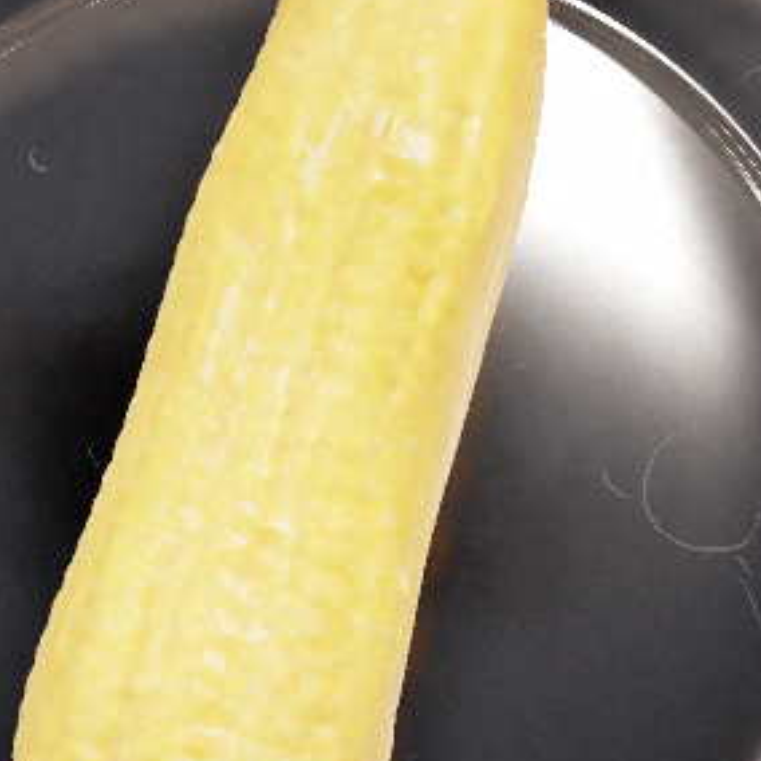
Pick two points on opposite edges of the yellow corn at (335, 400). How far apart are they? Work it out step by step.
Actual span ≈ 3.6 cm
Edges: (145, 355), (460, 431)
Span in the image = √((460 − 145)² + (431 − 355)²) = 324 px
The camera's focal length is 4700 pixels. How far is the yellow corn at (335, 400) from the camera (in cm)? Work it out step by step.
Distance = focal length × actual span ÷ span in the image = 4700 × 3.6 ÷ 324 = 52.2 cm
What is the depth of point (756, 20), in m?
0.566
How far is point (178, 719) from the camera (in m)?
0.503
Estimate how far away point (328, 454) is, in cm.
51.3
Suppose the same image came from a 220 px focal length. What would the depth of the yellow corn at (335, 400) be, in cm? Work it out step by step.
Distance = focal length × actual span ÷ span in the image = 220 × 3.6 ÷ 324 = 2.4 cm
